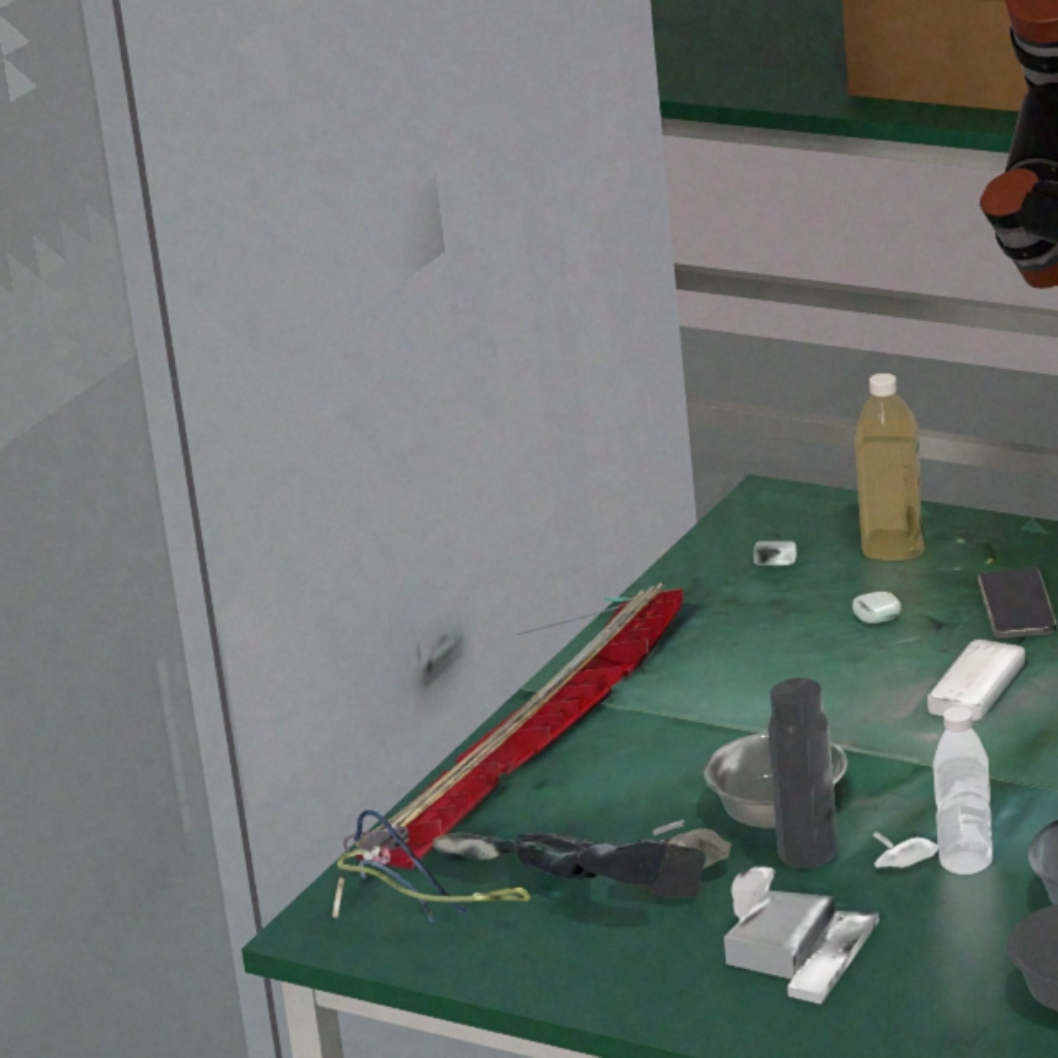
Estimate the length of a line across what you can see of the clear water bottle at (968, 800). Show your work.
Physical size ≈ 5.6 cm
Opposite edges: (935, 803), (989, 799)
Apparent size = √((989 − 935)² + (803 − 799)²) = 54 px
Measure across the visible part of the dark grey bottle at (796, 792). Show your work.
Physical size ≈ 6.3 cm
Opposite edges: (773, 794), (832, 790)
Apparent size = √((832 − 773)² + (794 − 790)²) = 59 px
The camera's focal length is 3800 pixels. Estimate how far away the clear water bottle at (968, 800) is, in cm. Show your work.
Depth = focal length × physical size ÷ apparent size = 3800 × 5.6 ÷ 54 = 394.1 cm
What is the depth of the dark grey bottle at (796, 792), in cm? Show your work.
Depth = focal length × physical size ÷ apparent size = 3800 × 6.3 ÷ 59 = 405.8 cm
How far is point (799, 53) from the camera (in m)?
6.364
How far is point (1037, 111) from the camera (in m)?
5.193
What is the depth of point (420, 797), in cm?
421.8
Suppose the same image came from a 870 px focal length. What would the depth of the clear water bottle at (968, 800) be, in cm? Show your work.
Depth = focal length × physical size ÷ apparent size = 870 × 5.6 ÷ 54 = 90.2 cm
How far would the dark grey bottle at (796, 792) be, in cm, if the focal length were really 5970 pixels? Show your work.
Depth = focal length × physical size ÷ apparent size = 5970 × 6.3 ÷ 59 = 637.5 cm
